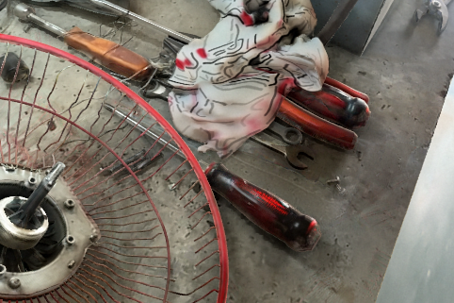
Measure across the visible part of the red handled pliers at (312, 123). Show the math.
Real size: about 7.9 cm
Edges: (279, 107), (354, 145)
Apparent size = sqrt((354 - 279)^2 + (145 - 107)^2) = 84 px
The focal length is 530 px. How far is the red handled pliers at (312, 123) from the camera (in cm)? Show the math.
Depth = focal length * real size / apparent size = 530 * 7.9 / 84 = 49.8 cm
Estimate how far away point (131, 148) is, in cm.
46.7
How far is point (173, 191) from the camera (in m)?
0.448
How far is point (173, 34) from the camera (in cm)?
52.6
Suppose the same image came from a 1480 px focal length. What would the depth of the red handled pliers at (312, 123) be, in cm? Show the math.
Depth = focal length * real size / apparent size = 1480 * 7.9 / 84 = 139.2 cm
